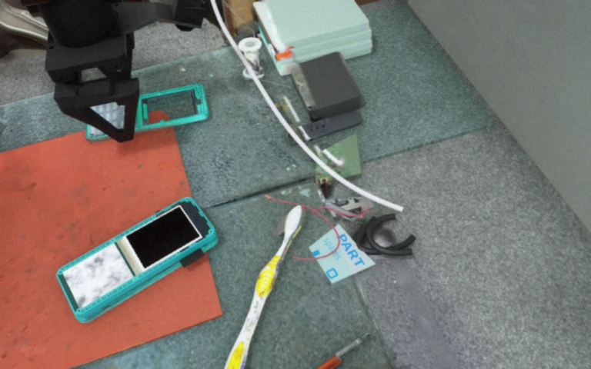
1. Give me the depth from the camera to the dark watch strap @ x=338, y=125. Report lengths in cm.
about 51.4 centimetres
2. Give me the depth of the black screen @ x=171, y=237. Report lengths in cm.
about 42.7 centimetres
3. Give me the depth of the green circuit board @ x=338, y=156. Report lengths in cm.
about 49.2 centimetres
